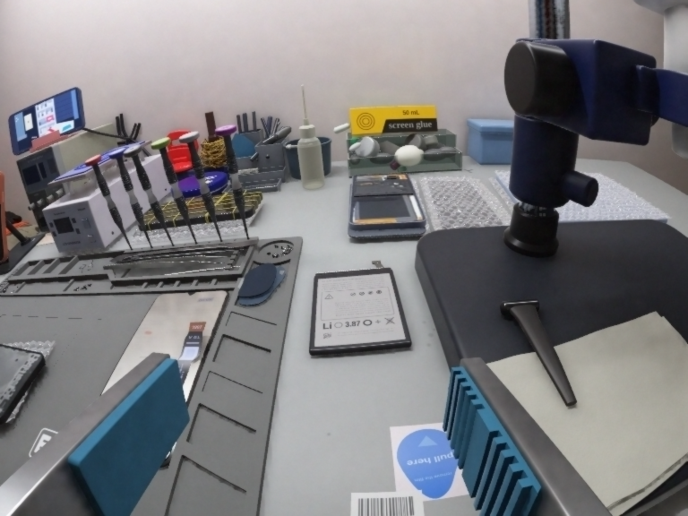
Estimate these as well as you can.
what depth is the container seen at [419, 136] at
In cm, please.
49.8
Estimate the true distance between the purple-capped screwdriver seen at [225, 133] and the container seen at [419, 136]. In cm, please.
32.4
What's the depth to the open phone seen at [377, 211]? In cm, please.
36.3
